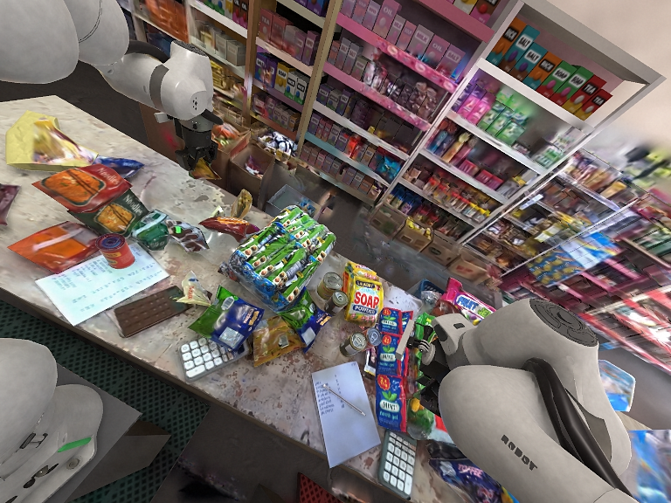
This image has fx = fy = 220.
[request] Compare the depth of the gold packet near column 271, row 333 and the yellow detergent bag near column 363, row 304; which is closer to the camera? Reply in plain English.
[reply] The gold packet, I think.
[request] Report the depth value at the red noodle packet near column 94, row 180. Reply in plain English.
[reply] Estimated at 59.1 centimeters.
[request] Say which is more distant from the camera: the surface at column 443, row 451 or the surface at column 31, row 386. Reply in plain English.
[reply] Looks like the surface at column 443, row 451.
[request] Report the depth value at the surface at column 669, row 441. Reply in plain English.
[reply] Roughly 67.2 centimeters from the viewpoint.
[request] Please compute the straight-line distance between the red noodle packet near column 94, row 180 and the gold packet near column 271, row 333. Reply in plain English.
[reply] That's roughly 62.2 centimeters.
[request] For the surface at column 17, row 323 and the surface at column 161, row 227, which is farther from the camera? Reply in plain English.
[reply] Farther: the surface at column 17, row 323
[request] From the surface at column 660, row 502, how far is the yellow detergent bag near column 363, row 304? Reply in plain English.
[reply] Roughly 100.6 centimeters in a straight line.
